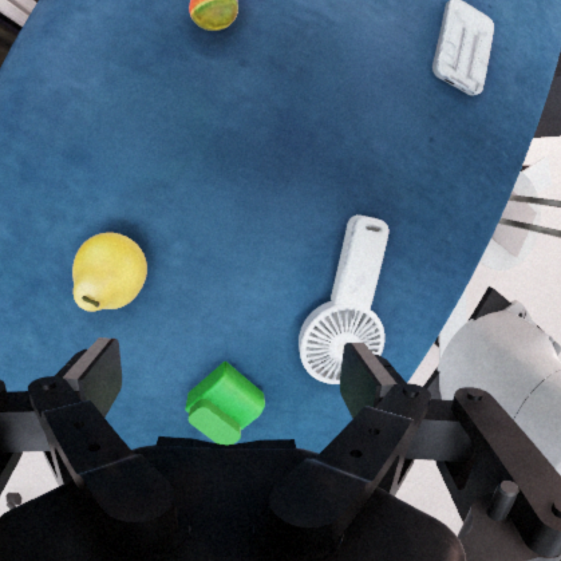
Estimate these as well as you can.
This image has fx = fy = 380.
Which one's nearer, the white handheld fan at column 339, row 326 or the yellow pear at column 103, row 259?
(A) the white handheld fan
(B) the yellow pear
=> B
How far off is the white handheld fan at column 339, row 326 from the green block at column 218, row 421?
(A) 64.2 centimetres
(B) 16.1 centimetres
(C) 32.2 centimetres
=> B
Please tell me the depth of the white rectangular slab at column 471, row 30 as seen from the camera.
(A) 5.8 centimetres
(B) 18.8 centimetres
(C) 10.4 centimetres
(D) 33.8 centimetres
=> D
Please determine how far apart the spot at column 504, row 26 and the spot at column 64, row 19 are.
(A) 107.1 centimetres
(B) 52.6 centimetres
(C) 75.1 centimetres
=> B
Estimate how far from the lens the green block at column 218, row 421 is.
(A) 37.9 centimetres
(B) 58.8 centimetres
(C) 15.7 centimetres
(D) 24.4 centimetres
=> A
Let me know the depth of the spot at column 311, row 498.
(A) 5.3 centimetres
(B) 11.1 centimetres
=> A
